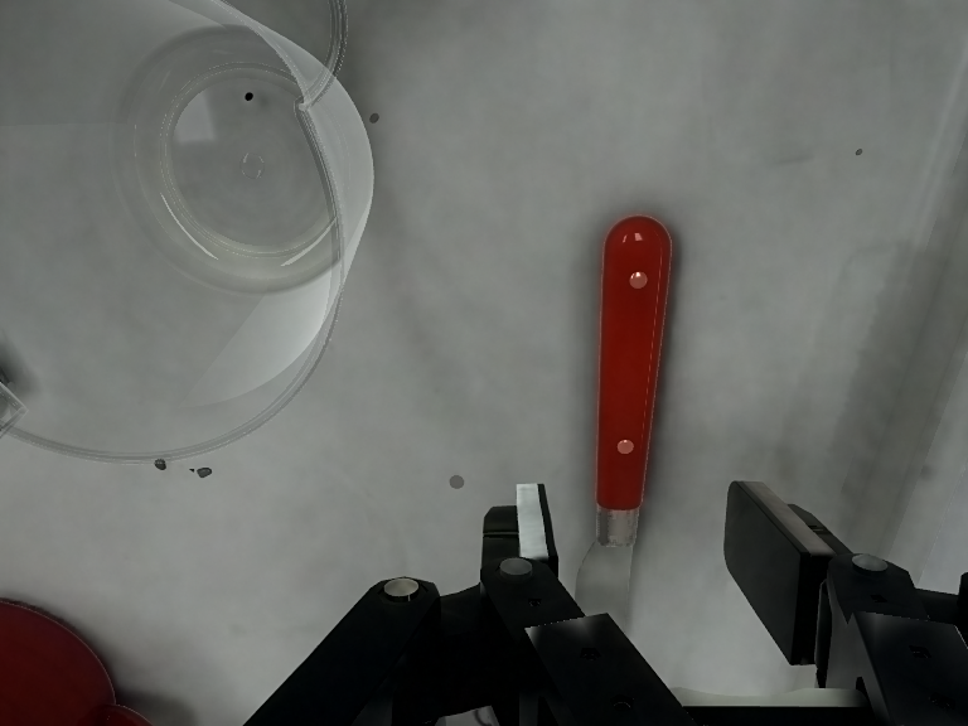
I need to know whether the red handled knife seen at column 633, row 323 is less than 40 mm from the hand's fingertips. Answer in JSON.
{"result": false}

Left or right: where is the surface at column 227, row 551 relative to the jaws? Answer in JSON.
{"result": "left"}

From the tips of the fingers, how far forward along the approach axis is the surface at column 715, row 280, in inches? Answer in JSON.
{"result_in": 1.8}

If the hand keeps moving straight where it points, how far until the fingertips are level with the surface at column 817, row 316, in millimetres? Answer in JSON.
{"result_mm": 48}

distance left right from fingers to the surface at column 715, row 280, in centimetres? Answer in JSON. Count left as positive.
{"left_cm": -2.9}

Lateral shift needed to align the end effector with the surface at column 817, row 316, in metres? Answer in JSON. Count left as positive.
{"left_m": -0.059}

